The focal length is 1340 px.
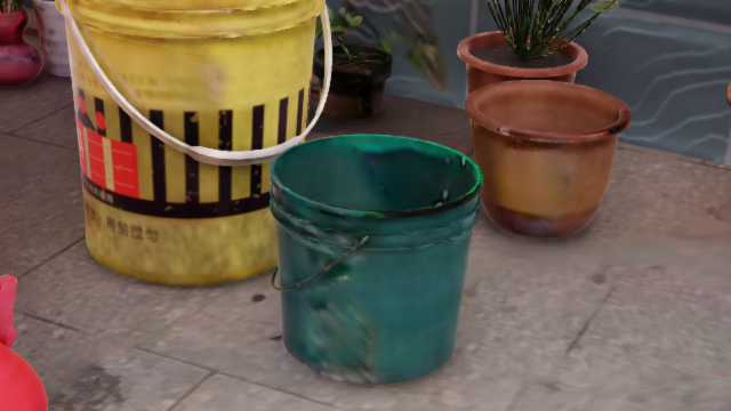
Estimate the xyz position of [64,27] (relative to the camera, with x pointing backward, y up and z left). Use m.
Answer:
(-2.103, 0.278, 0.471)

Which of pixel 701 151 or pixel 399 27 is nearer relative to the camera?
pixel 701 151

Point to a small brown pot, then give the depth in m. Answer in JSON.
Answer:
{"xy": [569, 137], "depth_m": 1.561}

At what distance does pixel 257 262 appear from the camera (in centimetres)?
154.1

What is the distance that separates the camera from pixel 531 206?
1.621 metres

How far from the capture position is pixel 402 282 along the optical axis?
1.292 m

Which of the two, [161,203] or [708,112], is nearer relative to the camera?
[161,203]

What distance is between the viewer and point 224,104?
4.704ft

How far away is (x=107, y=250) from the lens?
1539 millimetres

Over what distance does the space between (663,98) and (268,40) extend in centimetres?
71.4

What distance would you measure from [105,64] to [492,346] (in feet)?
1.668

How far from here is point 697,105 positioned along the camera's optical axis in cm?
189.1

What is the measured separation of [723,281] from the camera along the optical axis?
1.571 metres

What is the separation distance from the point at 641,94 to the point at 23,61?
93.9 centimetres

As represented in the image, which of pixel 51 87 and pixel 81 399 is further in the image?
pixel 51 87

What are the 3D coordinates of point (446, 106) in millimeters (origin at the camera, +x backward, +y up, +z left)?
(-2082, 153, -125)

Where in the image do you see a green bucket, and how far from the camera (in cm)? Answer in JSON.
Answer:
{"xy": [414, 220], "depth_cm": 126.4}

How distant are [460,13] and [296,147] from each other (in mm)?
689

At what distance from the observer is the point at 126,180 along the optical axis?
4.857 feet
